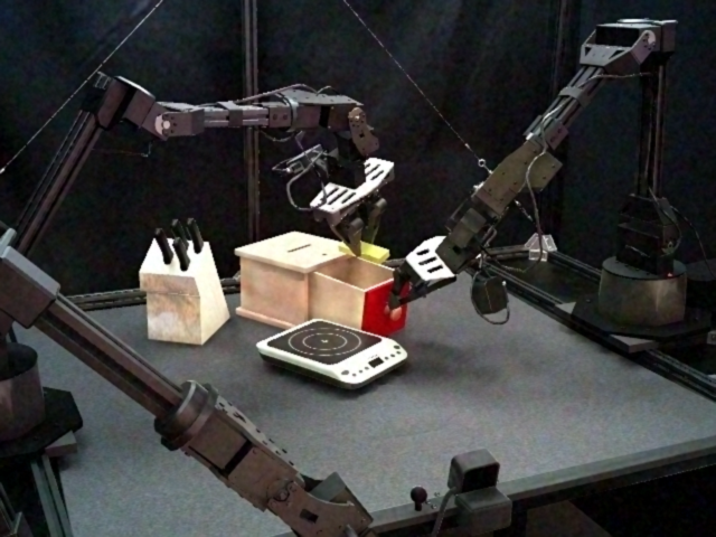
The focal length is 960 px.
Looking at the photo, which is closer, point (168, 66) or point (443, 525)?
point (443, 525)

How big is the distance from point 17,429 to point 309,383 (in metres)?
0.394

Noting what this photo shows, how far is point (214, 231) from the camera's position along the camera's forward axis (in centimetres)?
165.7

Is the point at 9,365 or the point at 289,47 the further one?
the point at 289,47

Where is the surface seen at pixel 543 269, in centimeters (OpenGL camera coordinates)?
(35.4, -0.1, -183.9)

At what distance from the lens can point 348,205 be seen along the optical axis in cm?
138.1

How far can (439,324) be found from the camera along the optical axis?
153.4cm

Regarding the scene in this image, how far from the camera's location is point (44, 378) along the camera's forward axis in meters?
1.304

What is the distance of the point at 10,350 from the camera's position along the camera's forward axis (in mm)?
1126

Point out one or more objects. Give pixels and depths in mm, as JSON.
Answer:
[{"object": "yellow block", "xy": [371, 250], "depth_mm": 1450}, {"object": "wooden box", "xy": [263, 297], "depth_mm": 1520}, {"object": "wooden knife block", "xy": [191, 294], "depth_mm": 1408}]

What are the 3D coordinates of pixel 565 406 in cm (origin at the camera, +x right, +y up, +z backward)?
(27.1, -18.1, -125.6)

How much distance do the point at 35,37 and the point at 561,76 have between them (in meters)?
0.943

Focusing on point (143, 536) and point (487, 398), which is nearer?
point (143, 536)

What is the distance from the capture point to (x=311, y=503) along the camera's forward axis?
631 millimetres

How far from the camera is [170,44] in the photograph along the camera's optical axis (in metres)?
1.537

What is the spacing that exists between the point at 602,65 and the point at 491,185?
22.5 cm

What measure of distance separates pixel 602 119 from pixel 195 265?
0.825 meters

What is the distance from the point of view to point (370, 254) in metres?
1.440
